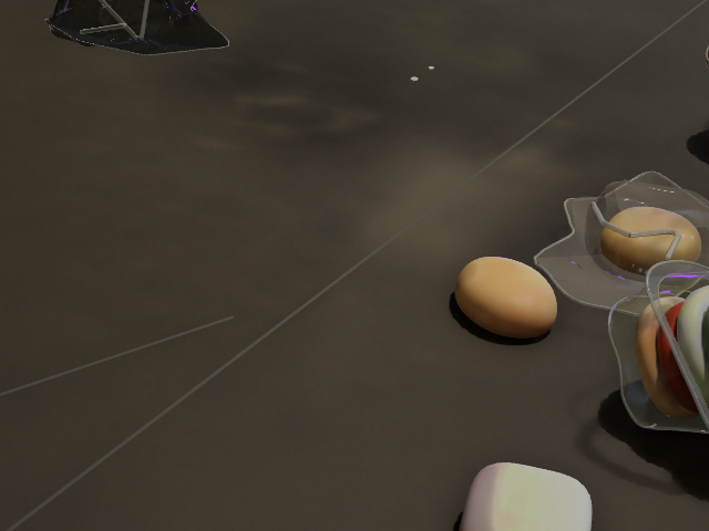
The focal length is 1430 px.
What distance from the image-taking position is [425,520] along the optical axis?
0.830 ft

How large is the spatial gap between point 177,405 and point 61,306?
4.0 cm

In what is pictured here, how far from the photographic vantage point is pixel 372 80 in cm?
39.0

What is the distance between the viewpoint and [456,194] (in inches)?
13.55

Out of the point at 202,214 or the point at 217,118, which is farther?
the point at 217,118

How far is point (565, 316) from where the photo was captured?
1.003 ft

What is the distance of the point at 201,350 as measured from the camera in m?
0.29

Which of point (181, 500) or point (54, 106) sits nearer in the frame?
point (181, 500)

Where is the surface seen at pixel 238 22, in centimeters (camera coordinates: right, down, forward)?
(-3.4, -7.1, 41.5)

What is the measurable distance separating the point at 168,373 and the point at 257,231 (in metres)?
0.05

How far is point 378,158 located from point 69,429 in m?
0.12

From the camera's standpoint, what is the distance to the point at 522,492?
248 mm

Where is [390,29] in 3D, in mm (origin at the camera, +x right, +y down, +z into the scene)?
(10, -69, 417)

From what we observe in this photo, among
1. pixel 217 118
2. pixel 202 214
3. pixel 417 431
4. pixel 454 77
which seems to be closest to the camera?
pixel 417 431

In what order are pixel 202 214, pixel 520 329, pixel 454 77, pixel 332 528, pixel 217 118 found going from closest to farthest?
pixel 332 528
pixel 520 329
pixel 202 214
pixel 217 118
pixel 454 77

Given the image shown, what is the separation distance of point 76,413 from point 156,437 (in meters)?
0.02

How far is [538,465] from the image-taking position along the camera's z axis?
26.7cm

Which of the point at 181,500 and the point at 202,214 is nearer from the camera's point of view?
the point at 181,500

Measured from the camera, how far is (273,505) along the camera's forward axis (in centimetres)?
25.4

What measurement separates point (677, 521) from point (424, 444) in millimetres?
48

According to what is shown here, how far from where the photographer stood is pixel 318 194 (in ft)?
1.12

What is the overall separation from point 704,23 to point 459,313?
6.89 inches

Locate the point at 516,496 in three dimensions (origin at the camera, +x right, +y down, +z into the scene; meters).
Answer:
(0.028, 0.040, 0.247)
